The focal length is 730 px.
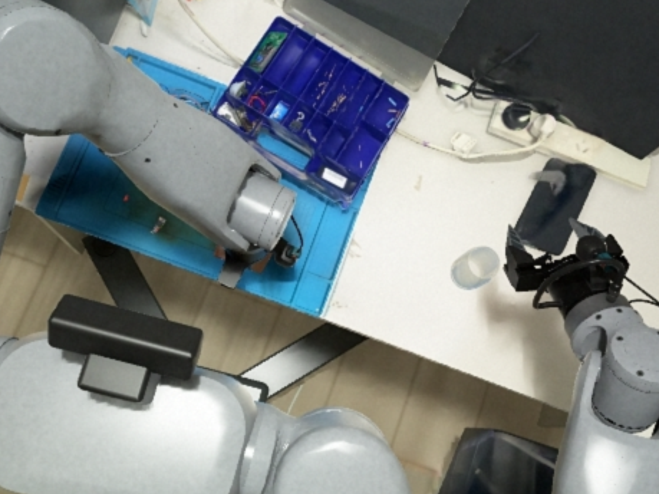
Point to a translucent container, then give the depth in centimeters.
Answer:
[480, 259], 114.5 centimeters

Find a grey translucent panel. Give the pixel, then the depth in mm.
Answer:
(417,10), 1073 mm

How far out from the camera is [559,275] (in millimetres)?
754

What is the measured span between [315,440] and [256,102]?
0.661 meters

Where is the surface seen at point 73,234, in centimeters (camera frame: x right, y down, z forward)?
(-61.8, -2.8, 178.9)

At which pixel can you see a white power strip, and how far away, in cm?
[596, 158], 121.2 cm

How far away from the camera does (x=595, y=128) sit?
1.204 m

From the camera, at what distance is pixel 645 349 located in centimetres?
71.0

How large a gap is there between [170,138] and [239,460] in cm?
30.4

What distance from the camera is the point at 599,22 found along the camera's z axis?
1.011 metres

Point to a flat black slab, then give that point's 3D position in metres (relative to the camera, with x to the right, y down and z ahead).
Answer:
(553, 206), at (0.372, -0.068, 1.199)

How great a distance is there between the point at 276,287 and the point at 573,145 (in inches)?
21.63

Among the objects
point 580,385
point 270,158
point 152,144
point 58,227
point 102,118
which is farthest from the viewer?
point 58,227

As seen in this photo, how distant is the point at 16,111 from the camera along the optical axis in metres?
0.572

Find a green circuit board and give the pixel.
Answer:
[266,58]

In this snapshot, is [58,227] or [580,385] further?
[58,227]

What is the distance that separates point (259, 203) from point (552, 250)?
57.4cm

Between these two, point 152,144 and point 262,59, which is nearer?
point 152,144

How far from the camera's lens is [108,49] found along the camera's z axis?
25.86 inches

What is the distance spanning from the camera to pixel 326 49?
1.157 m

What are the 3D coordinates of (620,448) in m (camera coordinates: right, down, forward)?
(0.283, 0.196, 0.688)

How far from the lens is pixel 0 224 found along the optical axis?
61.5 centimetres
